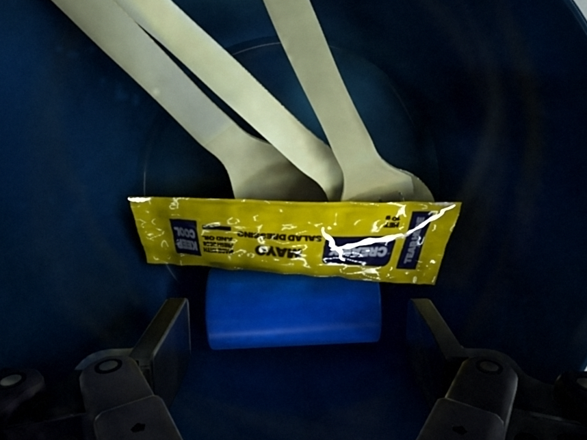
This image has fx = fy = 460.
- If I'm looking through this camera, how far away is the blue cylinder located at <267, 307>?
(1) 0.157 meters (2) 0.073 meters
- (1) 0.157 meters
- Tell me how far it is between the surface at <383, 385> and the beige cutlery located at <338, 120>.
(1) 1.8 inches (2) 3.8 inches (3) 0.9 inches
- (2) 3.8 inches
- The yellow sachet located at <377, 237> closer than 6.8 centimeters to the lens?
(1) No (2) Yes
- (1) No
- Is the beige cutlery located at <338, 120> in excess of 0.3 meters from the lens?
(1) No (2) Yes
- (1) No
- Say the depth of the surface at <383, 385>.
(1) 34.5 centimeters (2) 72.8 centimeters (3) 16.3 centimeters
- (3) 16.3 centimeters
